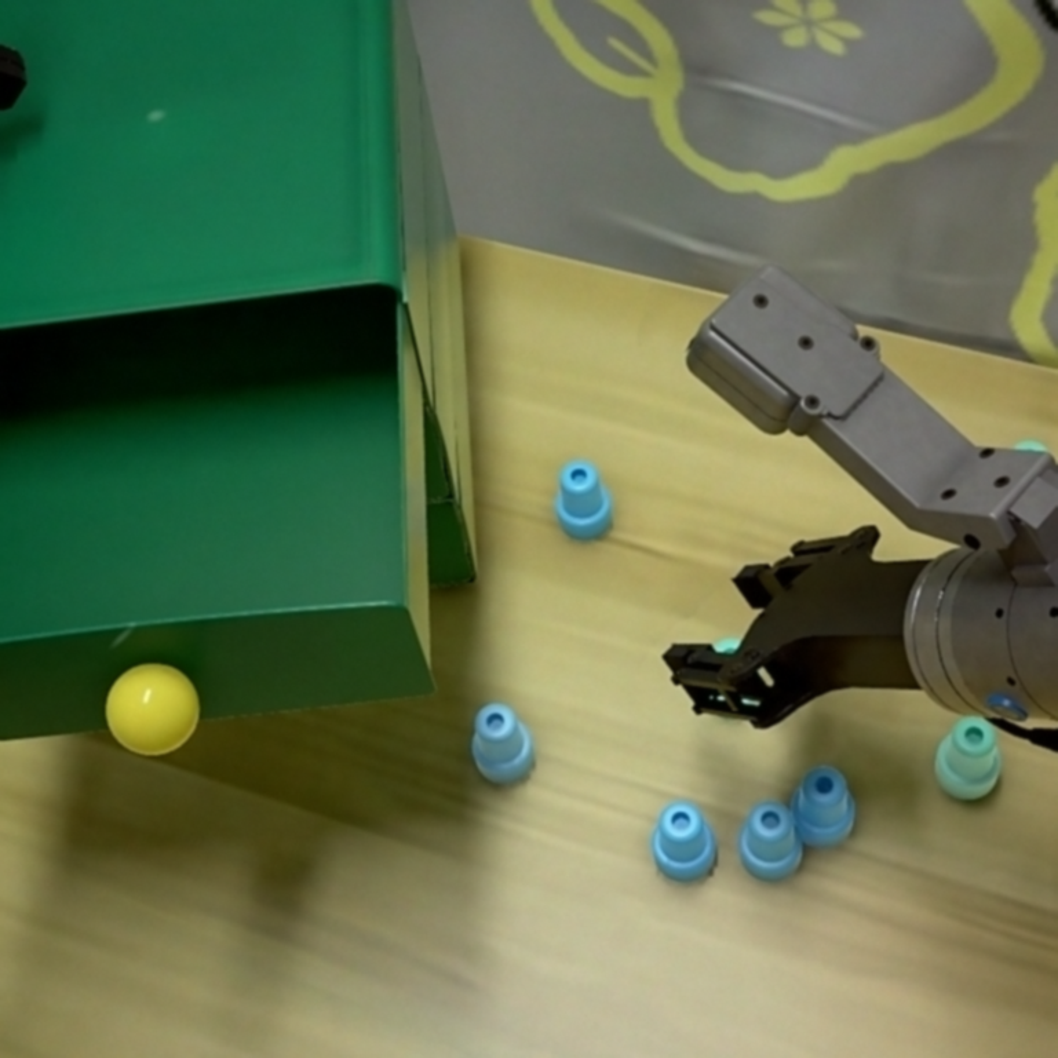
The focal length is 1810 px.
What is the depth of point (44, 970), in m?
0.78
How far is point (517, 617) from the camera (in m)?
0.84
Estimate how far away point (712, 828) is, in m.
0.78
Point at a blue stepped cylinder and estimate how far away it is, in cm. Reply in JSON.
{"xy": [576, 493], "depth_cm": 83.4}
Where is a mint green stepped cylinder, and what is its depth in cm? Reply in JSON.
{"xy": [955, 770], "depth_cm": 76.2}
